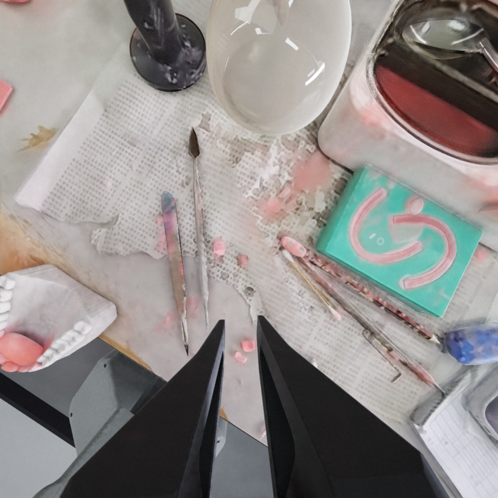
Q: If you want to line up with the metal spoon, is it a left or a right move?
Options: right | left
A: right
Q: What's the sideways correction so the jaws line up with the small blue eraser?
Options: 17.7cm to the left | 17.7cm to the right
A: 17.7cm to the right
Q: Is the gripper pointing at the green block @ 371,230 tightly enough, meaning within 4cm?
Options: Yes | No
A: No
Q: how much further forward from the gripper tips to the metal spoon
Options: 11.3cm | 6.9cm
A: 6.9cm
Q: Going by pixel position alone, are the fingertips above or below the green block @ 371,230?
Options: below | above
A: below
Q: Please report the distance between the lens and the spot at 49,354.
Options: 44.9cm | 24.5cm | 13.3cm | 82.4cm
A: 13.3cm
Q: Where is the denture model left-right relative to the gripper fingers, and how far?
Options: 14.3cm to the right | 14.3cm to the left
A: 14.3cm to the left
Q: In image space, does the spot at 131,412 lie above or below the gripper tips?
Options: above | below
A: below
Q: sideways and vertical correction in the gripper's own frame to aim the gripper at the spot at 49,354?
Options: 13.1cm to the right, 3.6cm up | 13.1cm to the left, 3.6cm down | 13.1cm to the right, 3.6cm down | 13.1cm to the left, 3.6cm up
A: 13.1cm to the left, 3.6cm down
